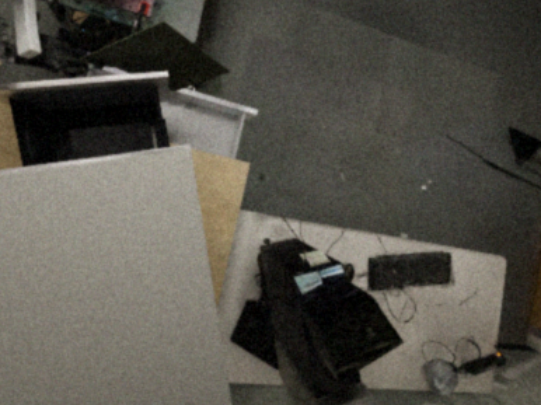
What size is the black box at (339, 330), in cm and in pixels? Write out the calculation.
Real size ≈ 22.2 cm
Edges: (315, 346), (379, 307)
Size in the image = √((379 - 315)² + (346 - 307)²) = 75 px
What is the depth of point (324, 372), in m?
1.005
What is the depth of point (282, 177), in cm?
212.9
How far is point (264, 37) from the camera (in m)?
2.065
